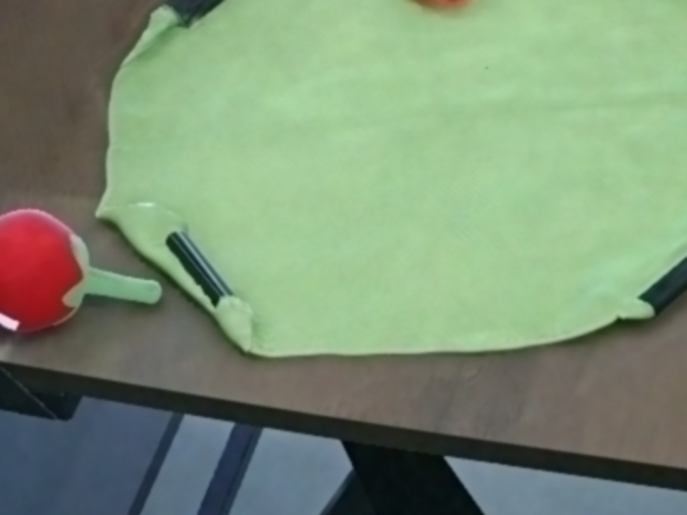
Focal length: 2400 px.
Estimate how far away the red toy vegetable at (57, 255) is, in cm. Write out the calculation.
Real span ≈ 4.5 cm
Edge pixels: (48, 214), (72, 314)
Span in pixels = √((72 − 48)² + (314 − 214)²) = 103 px
Depth = focal length × real span / span in pixels = 2400 × 4.5 / 103 = 104.9 cm
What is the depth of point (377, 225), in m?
1.071
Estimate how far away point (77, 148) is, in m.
1.145
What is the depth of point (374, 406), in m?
0.994
